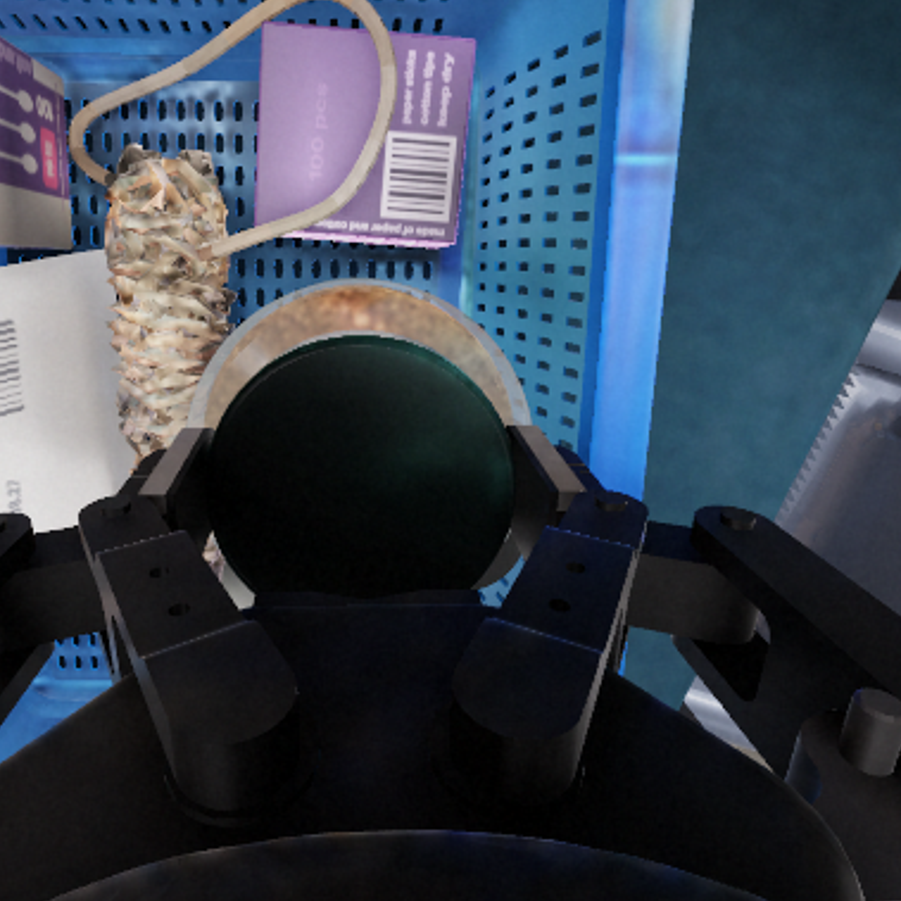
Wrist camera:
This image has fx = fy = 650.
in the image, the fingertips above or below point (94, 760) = Above
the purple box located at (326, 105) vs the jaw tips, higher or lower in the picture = Higher
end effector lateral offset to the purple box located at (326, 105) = Left: 0.4 inches
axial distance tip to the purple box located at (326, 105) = 3.6 inches
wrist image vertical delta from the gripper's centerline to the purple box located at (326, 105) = Up: 3.4 inches
